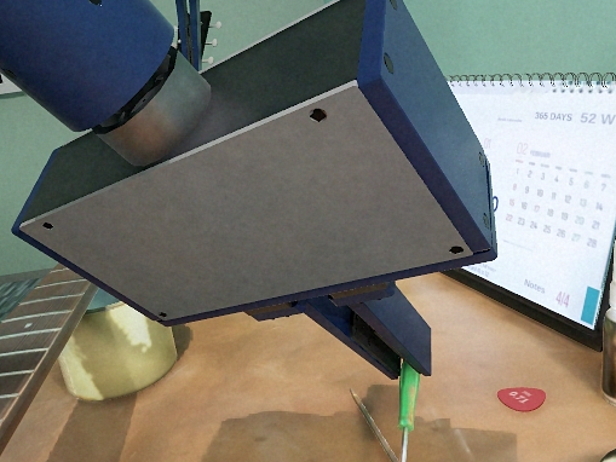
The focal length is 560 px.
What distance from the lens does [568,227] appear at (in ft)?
1.415

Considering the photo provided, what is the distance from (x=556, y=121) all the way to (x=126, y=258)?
36.3 centimetres

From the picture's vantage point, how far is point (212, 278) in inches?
8.40

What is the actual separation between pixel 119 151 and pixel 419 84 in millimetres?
91

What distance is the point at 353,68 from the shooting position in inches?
5.28

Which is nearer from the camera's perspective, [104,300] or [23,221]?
[23,221]

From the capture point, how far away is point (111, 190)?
175 mm

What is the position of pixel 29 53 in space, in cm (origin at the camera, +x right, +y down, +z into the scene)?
(-6.9, -4.4, 13.5)

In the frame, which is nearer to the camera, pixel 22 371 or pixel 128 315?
pixel 22 371

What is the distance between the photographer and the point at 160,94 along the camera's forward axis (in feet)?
0.511

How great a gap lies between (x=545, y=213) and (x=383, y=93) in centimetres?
36.5

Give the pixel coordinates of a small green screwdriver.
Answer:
(407, 415)

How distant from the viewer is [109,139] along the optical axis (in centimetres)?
16.3

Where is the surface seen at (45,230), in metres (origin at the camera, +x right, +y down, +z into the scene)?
(-0.096, 0.000, 0.200)

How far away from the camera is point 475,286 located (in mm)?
535

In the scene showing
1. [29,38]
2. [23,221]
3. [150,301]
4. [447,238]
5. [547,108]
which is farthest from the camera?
[547,108]

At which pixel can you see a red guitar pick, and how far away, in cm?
[528,403], 36.6 cm

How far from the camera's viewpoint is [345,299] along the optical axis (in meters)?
0.219

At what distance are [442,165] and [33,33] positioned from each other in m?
0.108
